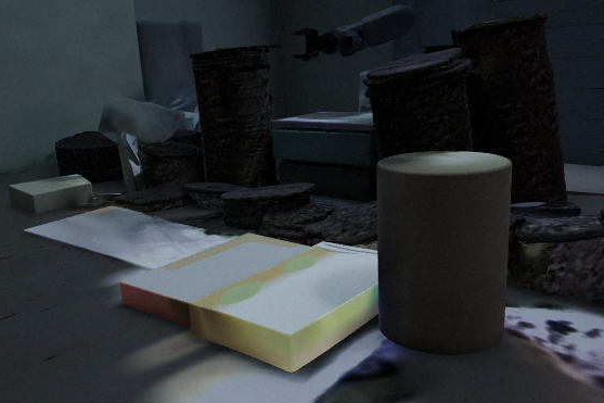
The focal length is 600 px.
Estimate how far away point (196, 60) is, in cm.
162.0
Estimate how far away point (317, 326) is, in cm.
71.1
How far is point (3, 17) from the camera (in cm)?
214.6
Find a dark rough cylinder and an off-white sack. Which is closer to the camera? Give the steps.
Dark rough cylinder: pixel (254, 92), depth ≈ 160.4 cm
Off-white sack: pixel (152, 117), depth ≈ 188.0 cm
Depths: 160.4 < 188.0
Answer: dark rough cylinder
